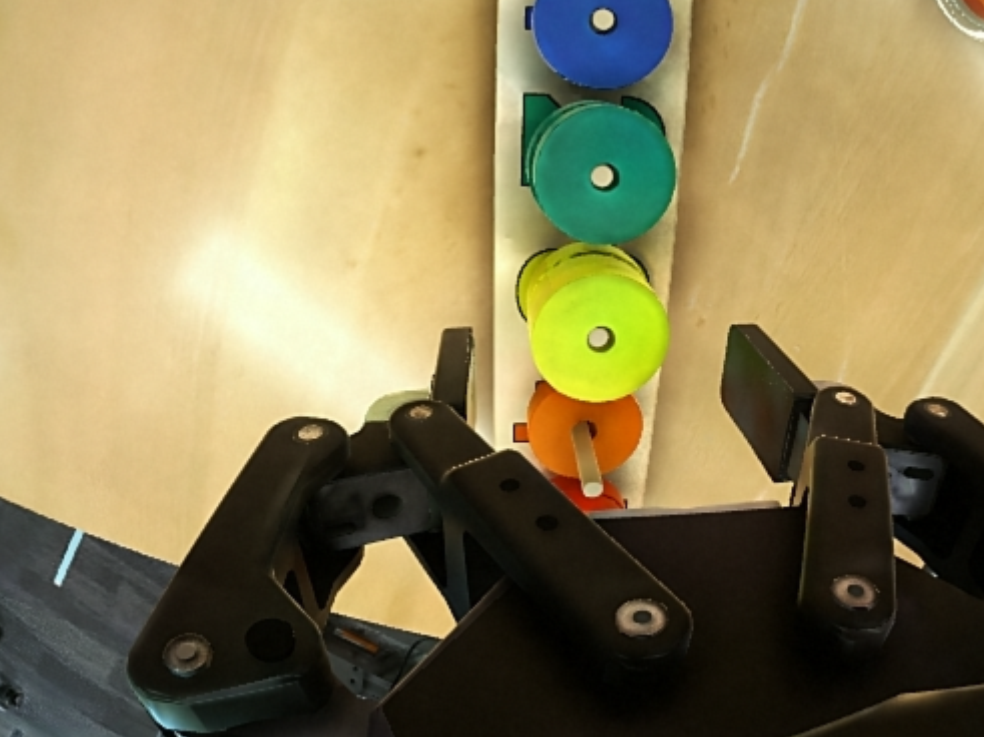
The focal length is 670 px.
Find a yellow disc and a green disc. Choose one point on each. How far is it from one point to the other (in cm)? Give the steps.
Yellow disc: pixel (630, 323), depth: about 17.1 cm
Green disc: pixel (588, 203), depth: about 16.6 cm
Gap in the image plane: about 3.3 cm
Depth gap = 17.1 - 16.6 = 0.5 cm
Straight-line distance = sqrt(gap in the image plane^2 + depth gap^2) = sqrt(3.3^2 + 0.5^2) = 3.3 cm
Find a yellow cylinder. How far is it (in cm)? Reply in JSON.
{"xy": [586, 249], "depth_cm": 18.4}
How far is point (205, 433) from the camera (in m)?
0.23
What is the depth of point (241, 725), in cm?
6.3
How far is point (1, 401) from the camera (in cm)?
21.1
